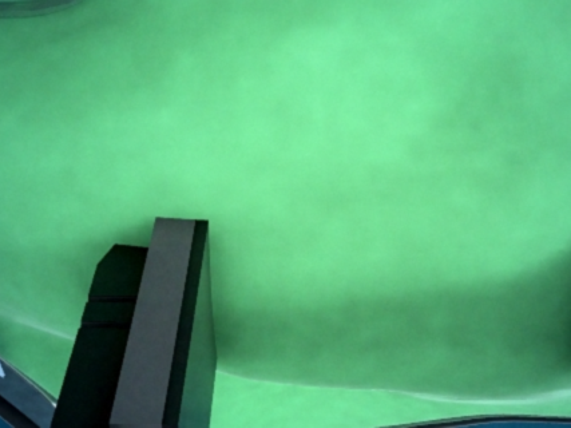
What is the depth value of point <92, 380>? 0.09 m.
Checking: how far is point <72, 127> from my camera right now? 0.10 m.
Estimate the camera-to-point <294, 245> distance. 0.10 m.
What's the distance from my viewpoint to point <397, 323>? 0.11 m.
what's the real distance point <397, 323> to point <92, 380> 0.04 m.
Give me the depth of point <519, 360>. 0.11 m.
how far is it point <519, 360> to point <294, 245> 0.03 m.
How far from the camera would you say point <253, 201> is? 0.10 m.
